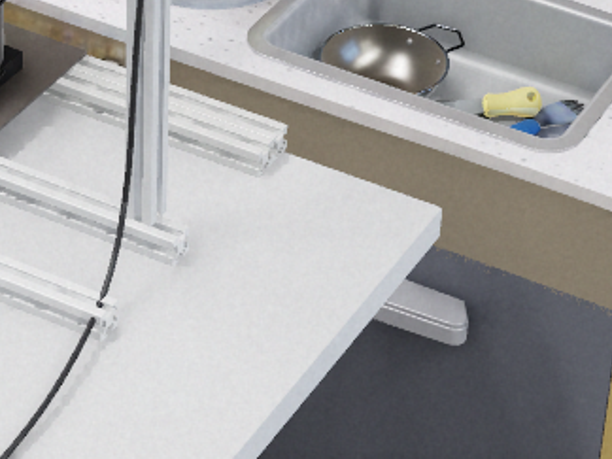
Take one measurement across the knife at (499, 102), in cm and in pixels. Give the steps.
True span ≈ 6.4 cm
Endpoints: (455, 102), (541, 102)
Span in the image = 541 - 455 = 86 px
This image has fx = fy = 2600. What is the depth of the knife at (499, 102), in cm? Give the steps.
Depth = focal length × true span / span in the image = 2600 × 6.4 / 86 = 193.5 cm
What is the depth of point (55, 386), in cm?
153.1
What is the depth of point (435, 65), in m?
1.95
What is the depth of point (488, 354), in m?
1.86
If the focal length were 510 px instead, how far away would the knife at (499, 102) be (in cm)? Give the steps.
Depth = focal length × true span / span in the image = 510 × 6.4 / 86 = 38.0 cm
